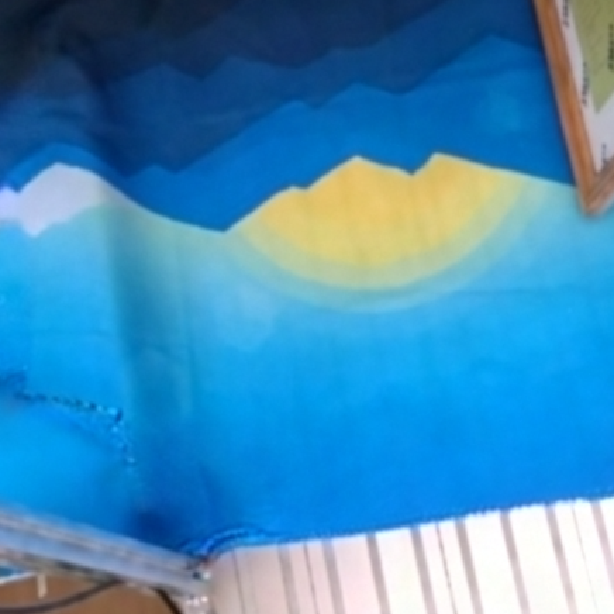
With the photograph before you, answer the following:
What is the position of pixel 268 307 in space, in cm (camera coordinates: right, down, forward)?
(-3.7, 0.0, 156.1)

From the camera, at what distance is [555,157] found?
5.096ft

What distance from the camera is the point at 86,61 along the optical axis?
5.173 ft

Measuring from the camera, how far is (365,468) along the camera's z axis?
1.517m

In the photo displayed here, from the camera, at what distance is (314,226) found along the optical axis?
1572 mm

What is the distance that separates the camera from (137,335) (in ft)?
4.986

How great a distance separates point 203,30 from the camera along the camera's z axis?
1633mm

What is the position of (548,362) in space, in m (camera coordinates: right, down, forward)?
(0.219, 0.050, 1.513)

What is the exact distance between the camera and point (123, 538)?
1.232 meters

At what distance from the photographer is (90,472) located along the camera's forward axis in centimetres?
146.7

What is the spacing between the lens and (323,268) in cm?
156.2

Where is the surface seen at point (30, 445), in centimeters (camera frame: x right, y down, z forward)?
(-24.7, 12.3, 147.8)
